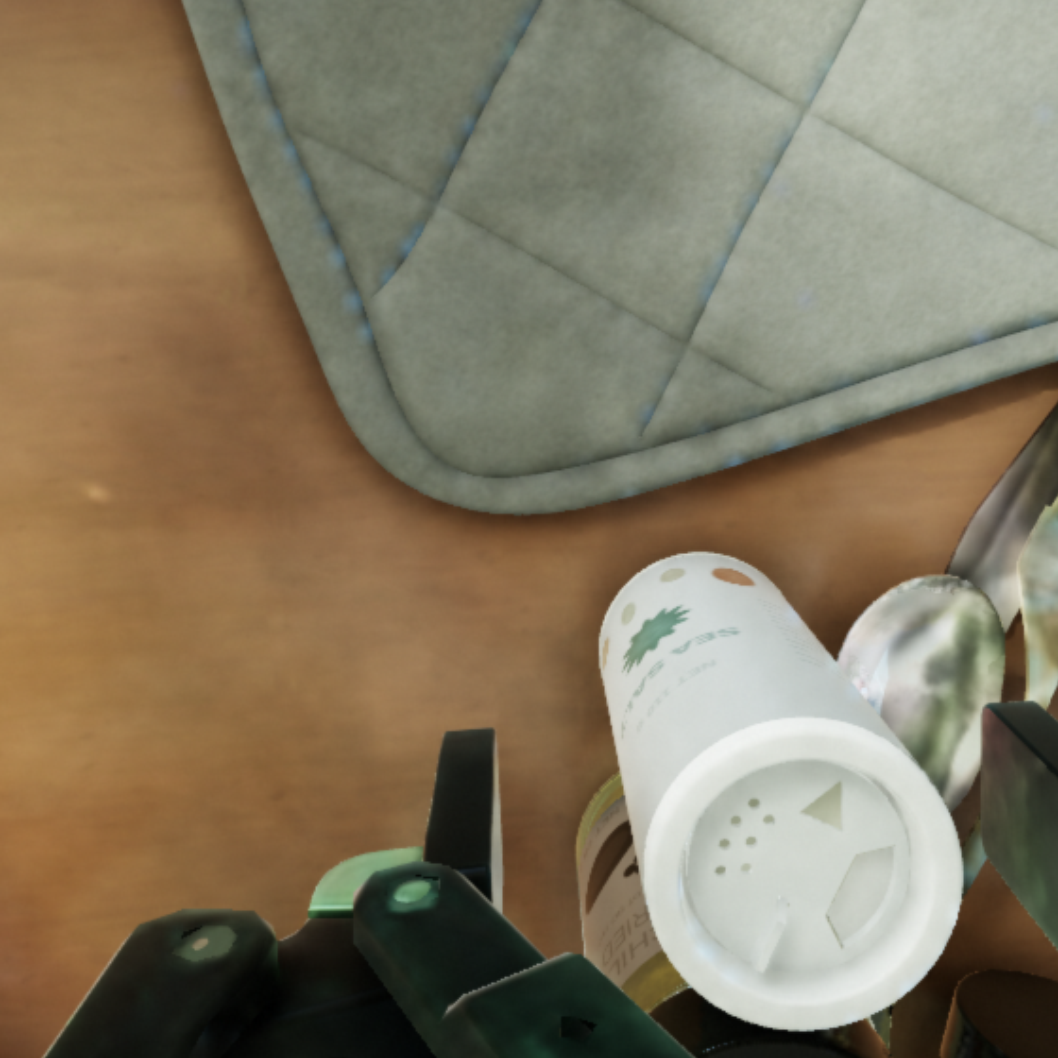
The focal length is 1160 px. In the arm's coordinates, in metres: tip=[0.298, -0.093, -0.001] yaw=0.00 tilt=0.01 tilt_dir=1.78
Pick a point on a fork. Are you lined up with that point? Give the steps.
Fork: pixel (1055, 592)
Where the gripper would land: (669, 622)
Gap right in the image ≈ 0.078 m
Gap up in the image ≈ 0.003 m
Image right, in the arm's axes = (cos(yaw), sin(yaw)) = (cos(0.00), sin(0.00)) = (1.000, 0.000)
Image up, in the arm's axes = (-sin(yaw), cos(yaw)) = (0.000, 1.000)
Move = gap right * image right + gap up * image up = 0.078 * (1.000, 0.000) + 0.003 * (0.000, 1.000) = (0.078, 0.003) m
Target = tip + move = (0.298, -0.093) + (0.078, 0.003) = (0.376, -0.090) m
Length of the move = sqrt(0.078^2 + 0.003^2) = 0.078 m
Lined up (within 0.02 m)? 0.078 >= 0.02, so no
